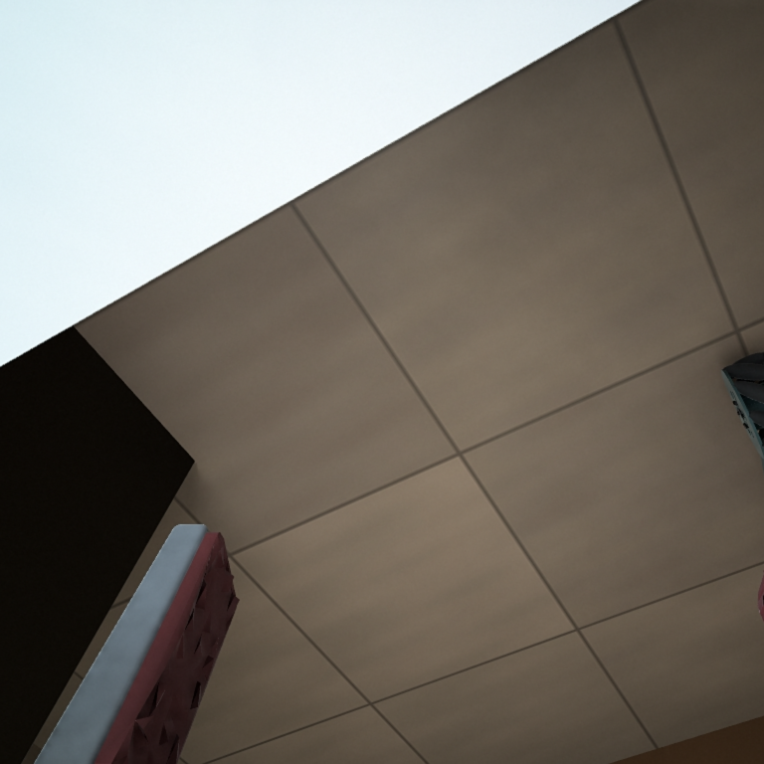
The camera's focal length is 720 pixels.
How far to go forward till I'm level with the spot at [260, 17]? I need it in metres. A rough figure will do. 0.08 metres
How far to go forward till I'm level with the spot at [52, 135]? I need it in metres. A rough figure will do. 0.08 metres
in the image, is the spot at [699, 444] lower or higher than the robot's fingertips higher
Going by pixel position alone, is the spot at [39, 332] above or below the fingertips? above
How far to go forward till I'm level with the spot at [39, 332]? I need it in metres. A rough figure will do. 0.08 metres
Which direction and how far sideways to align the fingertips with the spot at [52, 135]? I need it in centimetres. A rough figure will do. left 10 centimetres
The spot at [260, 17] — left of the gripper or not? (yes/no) yes
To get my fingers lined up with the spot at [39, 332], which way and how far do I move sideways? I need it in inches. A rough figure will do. left 5 inches
